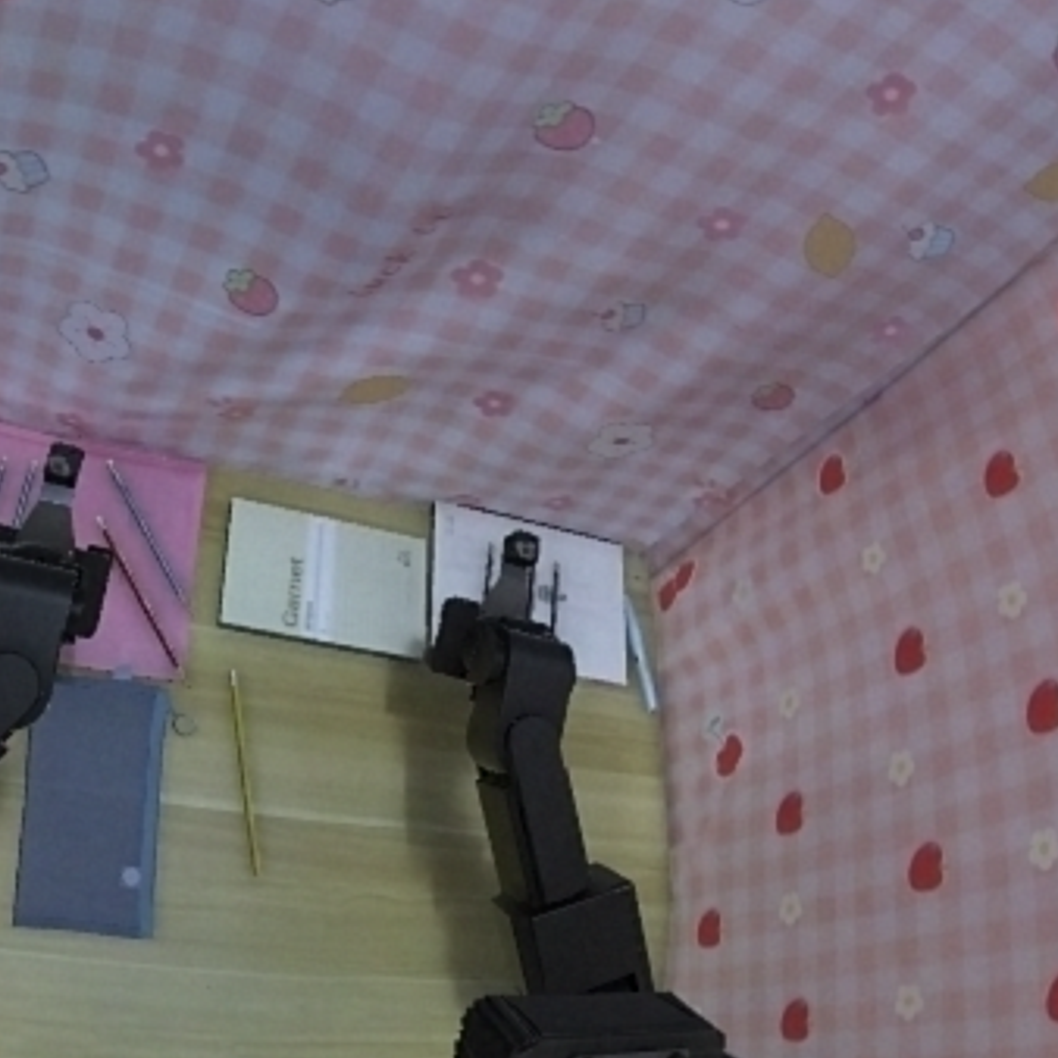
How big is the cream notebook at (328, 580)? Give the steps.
Real size ≈ 21.0 cm
Edge pixels: (222, 562), (425, 598)
Apparent size = √((425 − 222)² + (598 − 562)²) = 206 px
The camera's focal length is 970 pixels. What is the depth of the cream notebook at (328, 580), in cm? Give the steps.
Depth = focal length × real size / apparent size = 970 × 21.0 / 206 = 98.9 cm
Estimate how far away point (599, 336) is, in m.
0.797
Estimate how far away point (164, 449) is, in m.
0.950
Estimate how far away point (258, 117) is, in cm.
57.8
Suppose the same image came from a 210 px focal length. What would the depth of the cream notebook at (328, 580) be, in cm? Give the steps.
Depth = focal length × real size / apparent size = 210 × 21.0 / 206 = 21.4 cm
